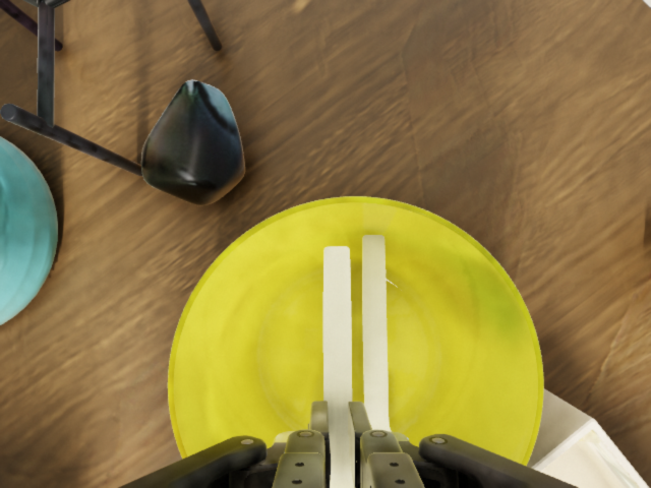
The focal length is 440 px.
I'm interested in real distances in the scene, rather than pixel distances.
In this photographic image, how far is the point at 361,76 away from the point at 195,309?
0.174 metres

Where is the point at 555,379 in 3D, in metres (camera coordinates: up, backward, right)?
(-0.084, -0.271, 0.143)

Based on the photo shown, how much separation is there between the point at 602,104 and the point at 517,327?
16.6 cm

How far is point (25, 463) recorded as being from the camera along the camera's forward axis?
270mm

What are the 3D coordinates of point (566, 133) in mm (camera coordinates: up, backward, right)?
(69, -275, 151)

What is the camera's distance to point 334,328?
7.44 inches

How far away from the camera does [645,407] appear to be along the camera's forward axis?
27.1 centimetres

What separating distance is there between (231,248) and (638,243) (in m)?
0.249

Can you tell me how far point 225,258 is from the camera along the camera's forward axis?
0.206 meters

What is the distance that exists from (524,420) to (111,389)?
0.773ft

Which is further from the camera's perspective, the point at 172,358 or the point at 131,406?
the point at 131,406

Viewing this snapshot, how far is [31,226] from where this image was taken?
0.797 ft

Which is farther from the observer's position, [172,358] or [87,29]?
[87,29]

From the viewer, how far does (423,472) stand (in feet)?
0.437

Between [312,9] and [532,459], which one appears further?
[312,9]

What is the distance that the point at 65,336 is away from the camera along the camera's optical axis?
27.2 cm

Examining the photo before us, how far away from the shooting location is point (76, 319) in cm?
27.2

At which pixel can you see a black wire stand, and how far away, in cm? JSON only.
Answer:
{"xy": [45, 56], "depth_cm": 18.1}
